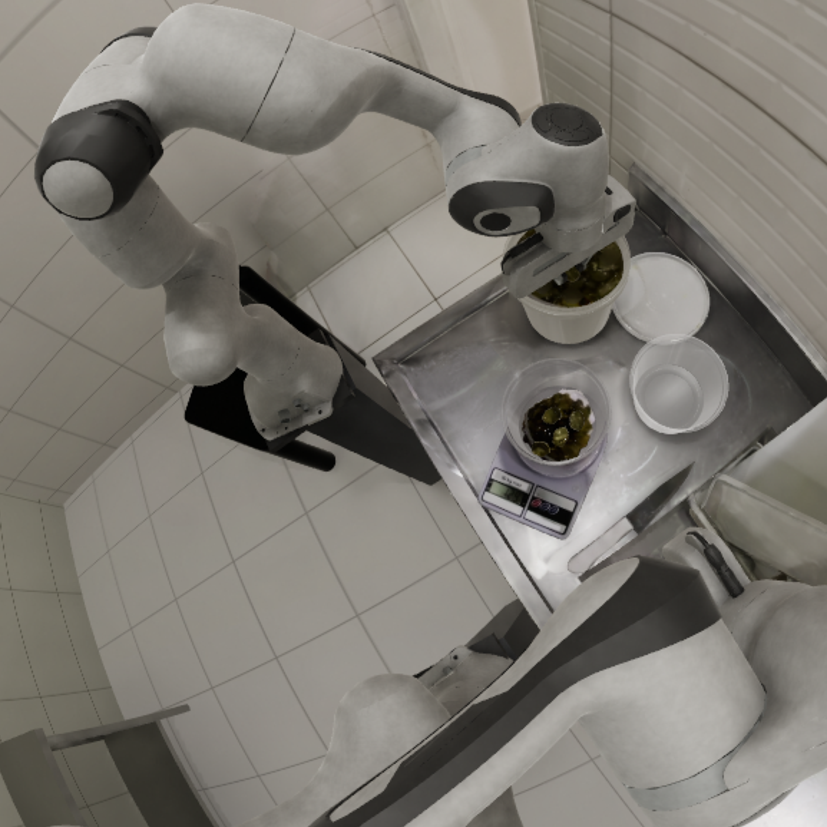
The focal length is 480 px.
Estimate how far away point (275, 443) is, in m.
0.86
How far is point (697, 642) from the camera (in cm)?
18.3
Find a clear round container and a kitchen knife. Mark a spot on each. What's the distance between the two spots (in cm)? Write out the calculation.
Clear round container: at (536, 377), depth ≈ 72.0 cm
Kitchen knife: at (631, 523), depth ≈ 70.0 cm
Difference in the image plane ≈ 27.5 cm
Depth difference = 72.0 - 70.0 = 2.0 cm
Distance = √(difference in the image plane² + depth difference²) = √(27.5² + 2.0²) = 27.6 cm
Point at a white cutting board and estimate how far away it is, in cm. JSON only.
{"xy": [820, 477], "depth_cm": 64.3}
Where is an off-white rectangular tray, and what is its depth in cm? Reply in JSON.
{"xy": [764, 528], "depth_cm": 71.6}
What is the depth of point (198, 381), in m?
0.54
